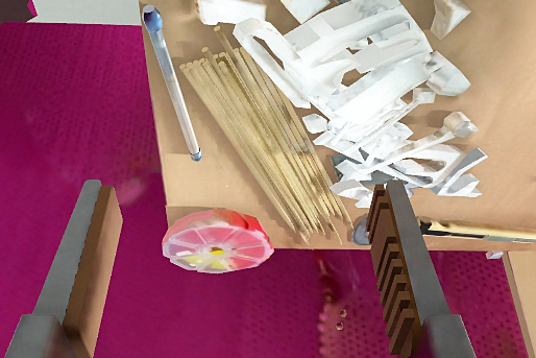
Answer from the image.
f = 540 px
### How much approach distance remains between the fingertips and the white foam offcut seen at [278, 47], in cm?
around 18.0 cm

### Does the round pink compartment box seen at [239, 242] lie on the left-hand or right-hand side of the gripper?
left

### Tell me how far into the scene the wooden skewer seen at [240, 149] sits, measured from the camera. Give it in cm.
around 41.4 cm

